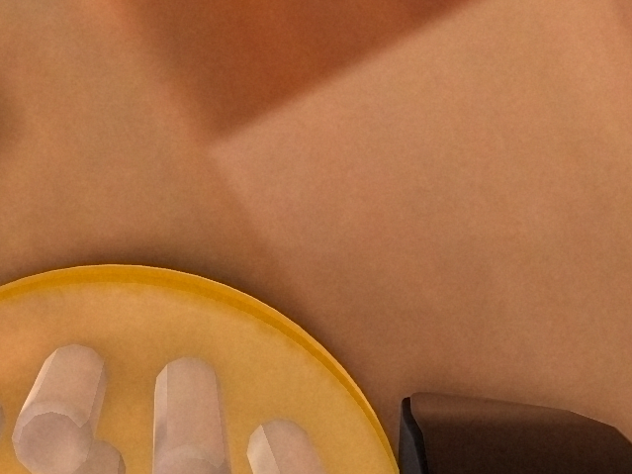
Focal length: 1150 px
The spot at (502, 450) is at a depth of 0.065 m.
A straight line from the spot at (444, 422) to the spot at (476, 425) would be 0.002 m long.
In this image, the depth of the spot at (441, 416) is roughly 0.071 m.
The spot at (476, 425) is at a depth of 0.068 m.
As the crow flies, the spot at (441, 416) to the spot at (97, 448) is 0.022 m.
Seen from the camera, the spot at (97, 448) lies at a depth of 0.072 m.
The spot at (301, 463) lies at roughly 0.067 m from the camera.
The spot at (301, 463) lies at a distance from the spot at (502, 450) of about 0.012 m.
